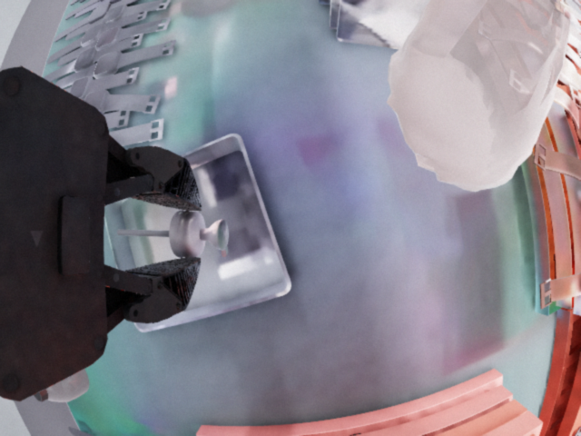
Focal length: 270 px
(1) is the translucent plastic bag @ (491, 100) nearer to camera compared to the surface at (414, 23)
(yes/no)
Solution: yes
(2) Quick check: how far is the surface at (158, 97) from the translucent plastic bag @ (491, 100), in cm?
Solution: About 31.0 cm apart.
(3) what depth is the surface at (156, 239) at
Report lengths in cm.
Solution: Its depth is about 24.3 cm.
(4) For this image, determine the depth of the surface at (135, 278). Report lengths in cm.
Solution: Around 10.4 cm.
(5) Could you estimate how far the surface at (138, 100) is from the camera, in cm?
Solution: 25.3 cm.
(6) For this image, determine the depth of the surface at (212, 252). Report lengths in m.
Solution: Depth: 0.238 m.
